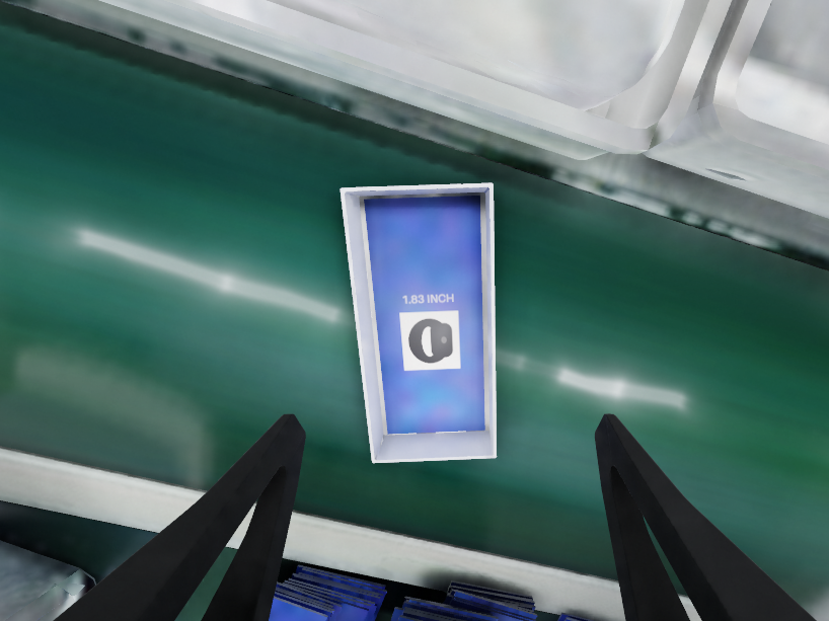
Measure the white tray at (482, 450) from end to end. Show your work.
Actual span: about 15.0 cm
Edges: (416, 185), (425, 460)
Span in pixels = sqrt((425 - 416)^2 + (460 - 185)^2) = 275 px
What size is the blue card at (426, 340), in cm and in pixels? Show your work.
Actual span: about 13.6 cm
Edges: (422, 197), (429, 432)
Span in pixels = sqrt((429 - 422)^2 + (432 - 197)^2) = 235 px
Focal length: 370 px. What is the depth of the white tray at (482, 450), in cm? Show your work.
Distance = focal length * actual span / span in pixels = 370 * 15.0 / 275 = 20.2 cm
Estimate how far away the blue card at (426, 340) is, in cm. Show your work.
Distance = focal length * actual span / span in pixels = 370 * 13.6 / 235 = 21.4 cm
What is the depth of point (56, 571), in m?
0.24
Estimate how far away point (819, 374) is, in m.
0.22
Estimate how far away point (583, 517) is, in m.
0.25
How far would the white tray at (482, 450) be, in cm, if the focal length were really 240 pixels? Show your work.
Distance = focal length * actual span / span in pixels = 240 * 15.0 / 275 = 13.1 cm
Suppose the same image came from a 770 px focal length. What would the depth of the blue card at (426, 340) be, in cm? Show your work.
Distance = focal length * actual span / span in pixels = 770 * 13.6 / 235 = 44.6 cm
